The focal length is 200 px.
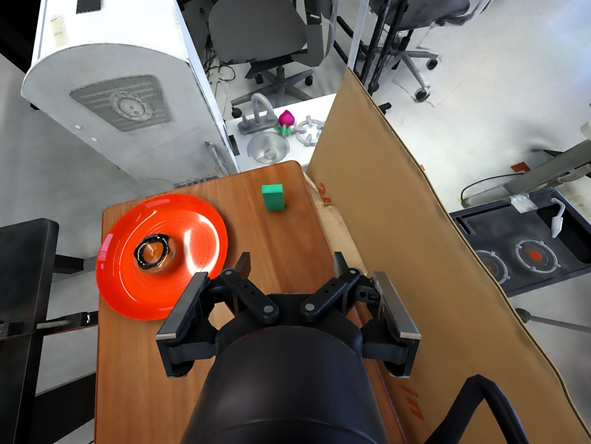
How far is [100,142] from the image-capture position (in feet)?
1.321

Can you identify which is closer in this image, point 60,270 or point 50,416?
point 50,416

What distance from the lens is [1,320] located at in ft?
0.917

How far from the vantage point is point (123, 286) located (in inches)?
11.18

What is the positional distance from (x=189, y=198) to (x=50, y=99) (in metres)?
0.272

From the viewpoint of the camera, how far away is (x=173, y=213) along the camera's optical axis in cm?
32.6

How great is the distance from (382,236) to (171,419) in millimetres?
331

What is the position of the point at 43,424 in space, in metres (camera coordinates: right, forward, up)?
(-0.412, 0.320, -0.330)

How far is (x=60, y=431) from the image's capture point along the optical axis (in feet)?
1.112

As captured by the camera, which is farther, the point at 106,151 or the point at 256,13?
the point at 256,13

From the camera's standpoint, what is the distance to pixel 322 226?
12.69 inches

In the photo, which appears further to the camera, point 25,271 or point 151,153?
point 151,153

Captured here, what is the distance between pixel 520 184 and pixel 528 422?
148.8 centimetres

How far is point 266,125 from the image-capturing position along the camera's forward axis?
760 millimetres

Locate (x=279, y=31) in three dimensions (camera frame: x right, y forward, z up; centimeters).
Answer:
(-8.1, 96.7, 93.6)

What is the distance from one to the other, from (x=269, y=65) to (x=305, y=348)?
1351mm

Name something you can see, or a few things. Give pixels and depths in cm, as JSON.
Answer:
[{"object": "pink toy beet", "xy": [284, 121], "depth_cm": 74.4}, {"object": "green block", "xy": [276, 191], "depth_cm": 27.6}]

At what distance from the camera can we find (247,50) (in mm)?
908
